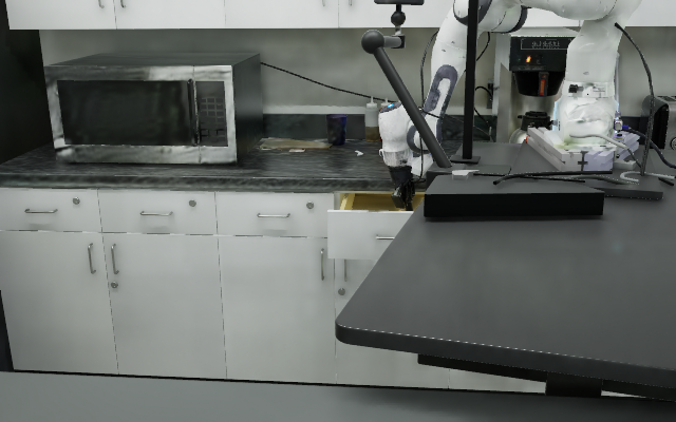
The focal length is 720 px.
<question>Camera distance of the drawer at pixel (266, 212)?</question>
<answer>2.40 m</answer>
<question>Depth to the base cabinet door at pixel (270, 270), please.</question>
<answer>2.46 m</answer>
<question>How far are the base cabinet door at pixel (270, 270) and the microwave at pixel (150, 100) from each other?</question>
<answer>0.71 m</answer>
